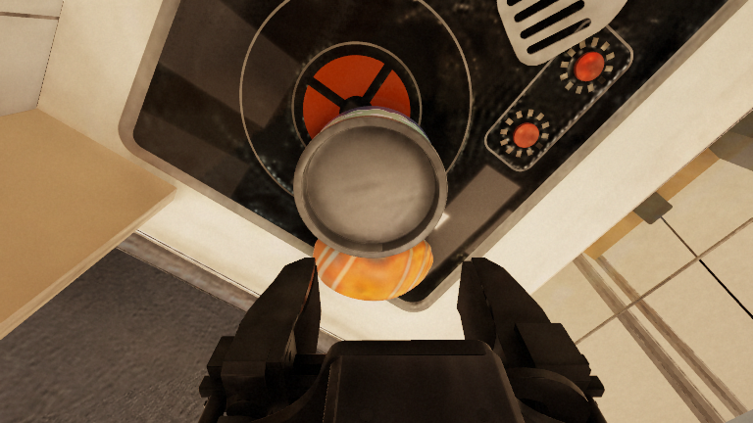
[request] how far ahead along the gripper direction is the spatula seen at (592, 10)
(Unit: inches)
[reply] 1.9 inches forward.
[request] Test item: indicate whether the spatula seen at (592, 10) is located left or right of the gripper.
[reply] I'd say right.
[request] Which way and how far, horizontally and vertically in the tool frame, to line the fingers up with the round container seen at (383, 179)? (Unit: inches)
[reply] To center the round container seen at (383, 179) on the tool axis, the gripper moves 0.1 inches to the left and 1.0 inches up.
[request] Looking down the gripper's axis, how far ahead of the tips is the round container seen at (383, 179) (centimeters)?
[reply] 3.9 centimeters more.
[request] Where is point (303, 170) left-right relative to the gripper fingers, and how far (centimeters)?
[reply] 3.6 centimeters to the left.
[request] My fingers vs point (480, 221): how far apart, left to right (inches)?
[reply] Approximately 2.0 inches to the right.
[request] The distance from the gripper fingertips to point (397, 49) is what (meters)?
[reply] Looks like 0.098 meters.
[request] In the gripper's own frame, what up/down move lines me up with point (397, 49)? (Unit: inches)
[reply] The up/down offset of point (397, 49) from the tool axis, in the tool frame, is 3.0 inches up.
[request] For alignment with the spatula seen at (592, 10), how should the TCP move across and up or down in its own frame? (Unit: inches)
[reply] Move the gripper 3.0 inches to the right and 3.5 inches up.
